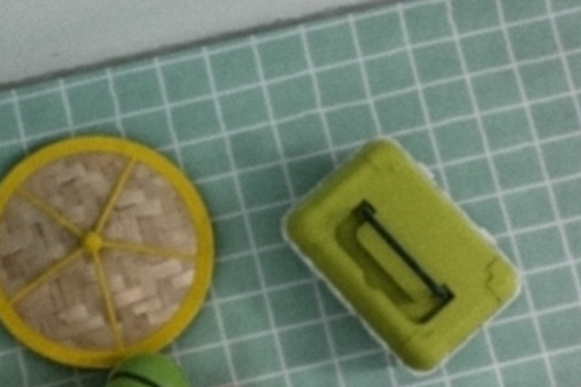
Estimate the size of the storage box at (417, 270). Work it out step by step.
Actual span ≈ 18.7 cm
Edges: (329, 174), (475, 333)
Apparent span = √((475 - 329)² + (333 - 174)²) = 216 px
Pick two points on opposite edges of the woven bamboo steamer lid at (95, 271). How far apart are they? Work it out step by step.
Actual span ≈ 21.5 cm
Edges: (95, 137), (95, 367)
Apparent span = 367 - 137 = 230 px
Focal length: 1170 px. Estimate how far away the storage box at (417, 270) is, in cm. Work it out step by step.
Distance from the camera = focal length × actual span / apparent span = 1170 × 18.7 / 216 = 101.3 cm
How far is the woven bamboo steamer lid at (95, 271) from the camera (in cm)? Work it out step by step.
Distance from the camera = focal length × actual span / apparent span = 1170 × 21.5 / 230 = 109.4 cm
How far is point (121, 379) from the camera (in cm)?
101.7
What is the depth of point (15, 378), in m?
1.085
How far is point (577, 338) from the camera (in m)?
1.071
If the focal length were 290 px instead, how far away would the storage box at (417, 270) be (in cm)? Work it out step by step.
Distance from the camera = focal length × actual span / apparent span = 290 × 18.7 / 216 = 25.1 cm
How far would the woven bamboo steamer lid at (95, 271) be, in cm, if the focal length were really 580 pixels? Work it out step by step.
Distance from the camera = focal length × actual span / apparent span = 580 × 21.5 / 230 = 54.2 cm
